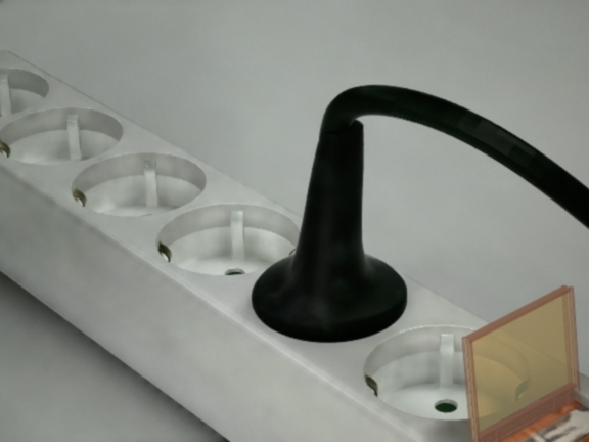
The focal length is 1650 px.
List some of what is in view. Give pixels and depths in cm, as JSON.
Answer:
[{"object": "black power cable", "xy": [520, 156], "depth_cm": 35.2}]

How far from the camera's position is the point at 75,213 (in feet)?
1.501

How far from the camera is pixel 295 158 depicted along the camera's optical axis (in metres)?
0.575

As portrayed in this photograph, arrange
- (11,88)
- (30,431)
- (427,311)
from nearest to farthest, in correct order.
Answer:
(427,311)
(30,431)
(11,88)

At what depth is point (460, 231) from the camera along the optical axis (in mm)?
528

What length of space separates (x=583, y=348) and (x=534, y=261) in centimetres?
4.9

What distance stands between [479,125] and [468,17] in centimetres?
33.4

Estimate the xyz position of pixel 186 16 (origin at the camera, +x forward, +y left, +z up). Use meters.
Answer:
(0.689, 0.045, 0.085)

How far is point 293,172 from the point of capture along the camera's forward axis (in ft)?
1.856

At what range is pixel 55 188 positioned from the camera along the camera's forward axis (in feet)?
1.539

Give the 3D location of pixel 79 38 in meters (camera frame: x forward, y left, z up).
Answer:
(0.671, 0.088, 0.075)

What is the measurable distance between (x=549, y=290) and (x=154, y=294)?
0.424ft

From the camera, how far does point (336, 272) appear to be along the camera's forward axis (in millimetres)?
397

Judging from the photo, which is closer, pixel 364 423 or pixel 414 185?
pixel 364 423

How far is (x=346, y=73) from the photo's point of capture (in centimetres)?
63.6

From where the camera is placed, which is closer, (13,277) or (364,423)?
(364,423)

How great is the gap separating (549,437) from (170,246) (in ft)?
0.438

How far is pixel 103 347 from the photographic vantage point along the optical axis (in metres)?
0.471
